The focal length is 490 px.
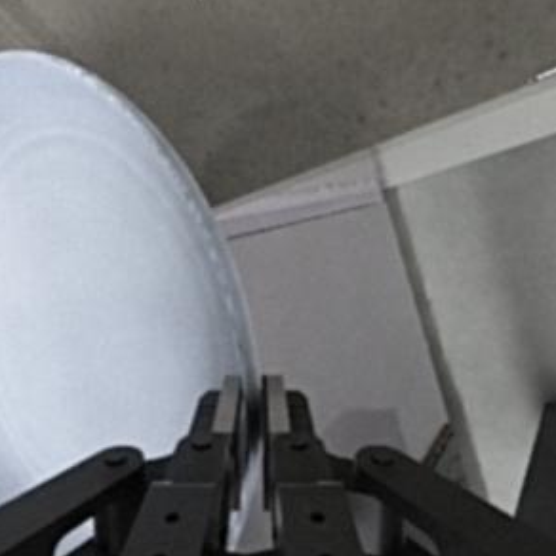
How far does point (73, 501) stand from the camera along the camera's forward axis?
94mm

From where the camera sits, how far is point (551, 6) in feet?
0.57

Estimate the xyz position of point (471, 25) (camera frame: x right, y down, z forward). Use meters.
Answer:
(0.072, -0.096, 0.188)

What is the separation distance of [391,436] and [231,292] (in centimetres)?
73.4

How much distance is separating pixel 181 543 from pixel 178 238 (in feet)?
0.37

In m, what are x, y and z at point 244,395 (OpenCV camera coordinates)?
(-0.010, 0.033, 0.140)

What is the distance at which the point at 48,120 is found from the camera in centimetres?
20.2

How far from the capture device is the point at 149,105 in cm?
28.6

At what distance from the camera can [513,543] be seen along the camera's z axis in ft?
0.28

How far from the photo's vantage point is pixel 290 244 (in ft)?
2.22

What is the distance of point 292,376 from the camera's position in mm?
623

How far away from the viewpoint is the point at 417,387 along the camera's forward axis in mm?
922

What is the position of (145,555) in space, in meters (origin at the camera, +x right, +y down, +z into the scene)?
(-0.020, 0.042, 0.075)

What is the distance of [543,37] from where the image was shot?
0.578 ft
